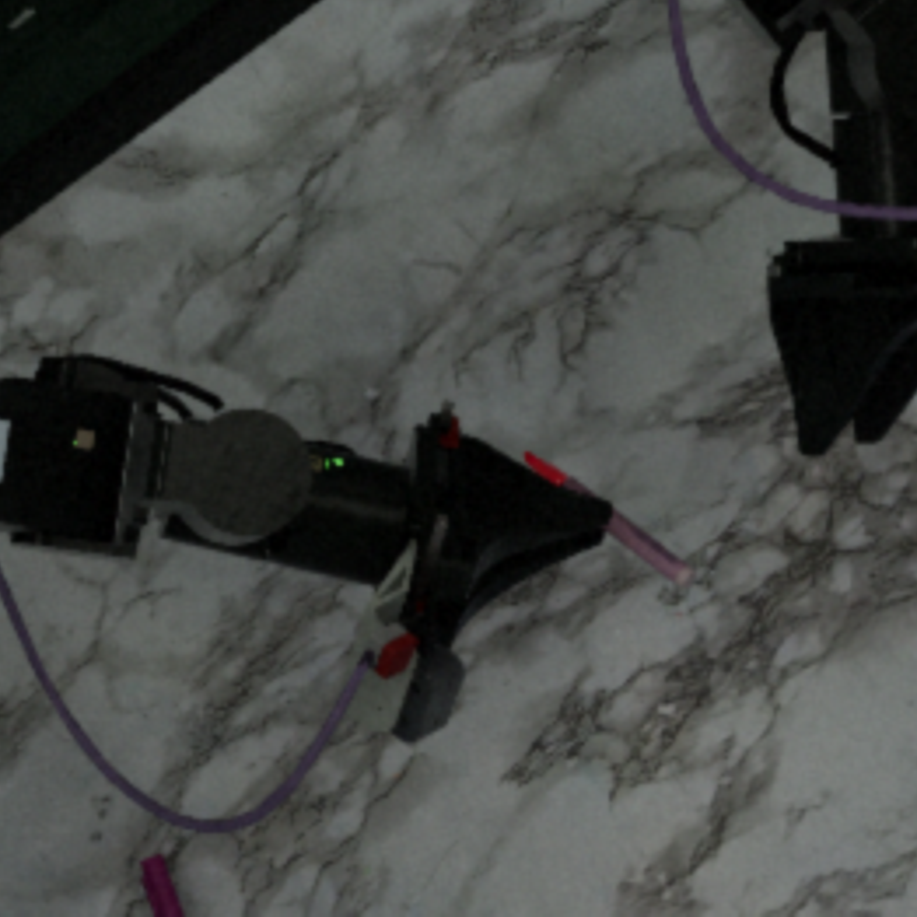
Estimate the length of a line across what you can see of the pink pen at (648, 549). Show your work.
True size ≈ 5.1 cm
Opposite edges: (609, 518), (692, 583)
Apparent size = √((692 − 609)² + (583 − 518)²) = 105 px
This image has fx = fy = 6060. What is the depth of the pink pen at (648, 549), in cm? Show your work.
Distance from the camera = focal length × true size / apparent size = 6060 × 5.1 / 105 = 294.3 cm
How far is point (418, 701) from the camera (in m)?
2.70
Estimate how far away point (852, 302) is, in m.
2.76
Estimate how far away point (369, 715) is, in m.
2.71
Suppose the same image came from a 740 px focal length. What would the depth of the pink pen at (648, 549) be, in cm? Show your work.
Distance from the camera = focal length × true size / apparent size = 740 × 5.1 / 105 = 35.9 cm
